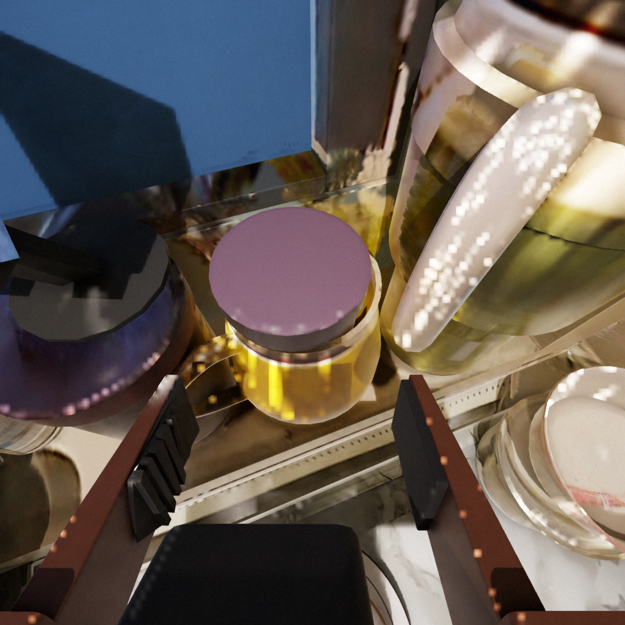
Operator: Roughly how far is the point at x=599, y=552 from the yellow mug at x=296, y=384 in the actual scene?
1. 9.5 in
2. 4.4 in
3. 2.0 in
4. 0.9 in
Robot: 1.
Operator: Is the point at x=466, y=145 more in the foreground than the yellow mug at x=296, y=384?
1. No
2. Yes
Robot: 2.
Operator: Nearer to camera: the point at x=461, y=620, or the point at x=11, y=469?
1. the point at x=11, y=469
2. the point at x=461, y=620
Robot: 2.
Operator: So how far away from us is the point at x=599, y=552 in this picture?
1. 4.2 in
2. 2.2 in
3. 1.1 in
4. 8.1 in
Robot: 4.
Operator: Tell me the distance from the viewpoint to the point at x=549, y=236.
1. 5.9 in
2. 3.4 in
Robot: 2.
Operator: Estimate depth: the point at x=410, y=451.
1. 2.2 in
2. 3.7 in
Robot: 2.
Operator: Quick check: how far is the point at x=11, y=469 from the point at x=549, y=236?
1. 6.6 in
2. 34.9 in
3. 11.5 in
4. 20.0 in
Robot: 3.
